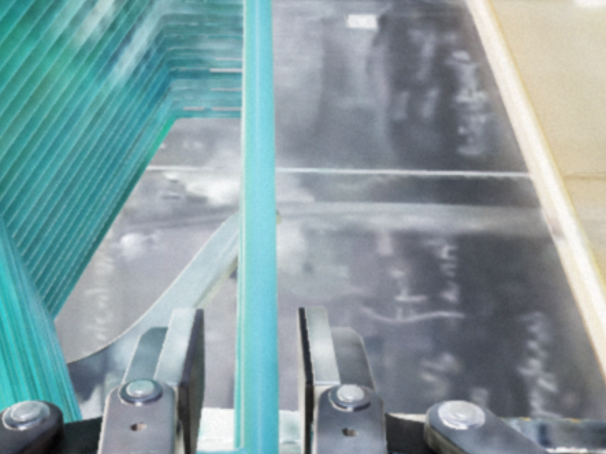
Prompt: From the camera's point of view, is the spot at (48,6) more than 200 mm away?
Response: Yes

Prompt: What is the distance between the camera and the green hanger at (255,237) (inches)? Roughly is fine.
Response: 8 in

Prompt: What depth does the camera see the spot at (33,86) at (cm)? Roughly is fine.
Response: 36 cm

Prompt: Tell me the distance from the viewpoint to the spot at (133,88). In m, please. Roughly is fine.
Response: 0.47 m

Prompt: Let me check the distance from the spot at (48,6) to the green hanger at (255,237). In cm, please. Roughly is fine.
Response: 19 cm

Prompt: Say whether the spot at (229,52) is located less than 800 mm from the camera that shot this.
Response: Yes

